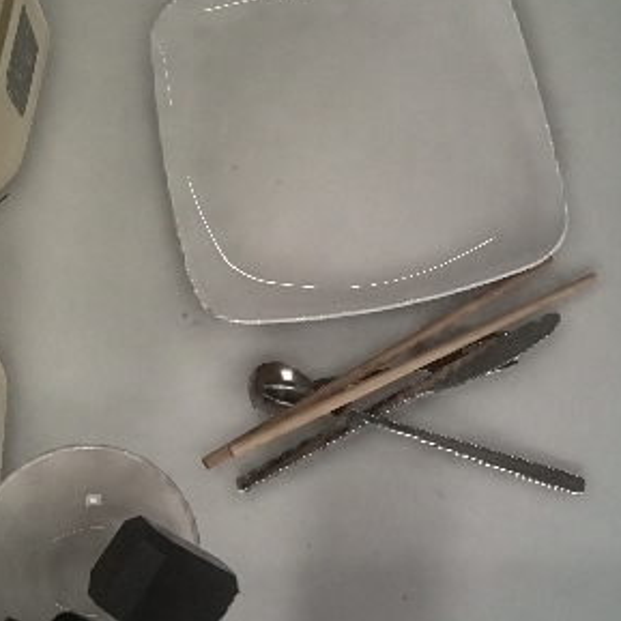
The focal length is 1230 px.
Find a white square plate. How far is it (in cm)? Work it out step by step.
Location: (271, 130)
Endpoints: (165, 177), (541, 99)
Size in the image = sqrt((541 - 165)**2 + (177 - 99)**2) = 384 px
Actual size ~ 23.8 cm
Distance from the camera = focal length * actual size / size in the image = 1230 * 23.8 / 384 = 76.2 cm
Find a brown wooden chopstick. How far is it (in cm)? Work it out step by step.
Location: (349, 394)
Endpoints: (229, 452), (595, 275)
Size in the image = sqrt((595 - 229)**2 + (452 - 275)**2) = 407 px
Actual size ~ 24.1 cm
Distance from the camera = focal length * actual size / size in the image = 1230 * 24.1 / 407 = 72.8 cm
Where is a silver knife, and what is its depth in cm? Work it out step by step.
Location: (484, 362)
Endpoints: (376, 416), (560, 320)
Size in the image = sqrt((560 - 376)**2 + (416 - 320)**2) = 208 px
Actual size ~ 12.1 cm
Distance from the camera = focal length * actual size / size in the image = 1230 * 12.1 / 208 = 71.6 cm
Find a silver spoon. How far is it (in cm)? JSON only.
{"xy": [570, 480], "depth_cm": 69.6}
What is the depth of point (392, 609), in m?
0.686
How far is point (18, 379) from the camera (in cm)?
74.9
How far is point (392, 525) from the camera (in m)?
0.701
